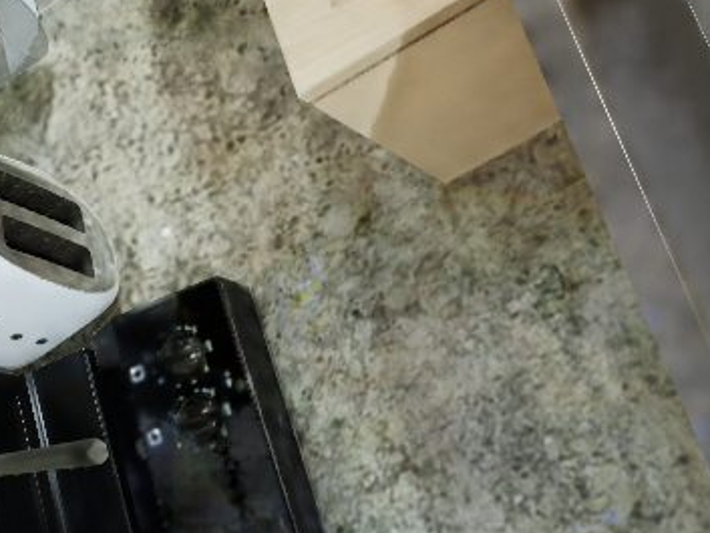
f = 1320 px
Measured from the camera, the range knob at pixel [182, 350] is 1.36 meters away.
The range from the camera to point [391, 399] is 1.35 meters.
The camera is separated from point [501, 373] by 1.30 meters.
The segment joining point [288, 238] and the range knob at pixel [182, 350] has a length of 0.18 meters.
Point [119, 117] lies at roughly 1.60 meters from the camera.
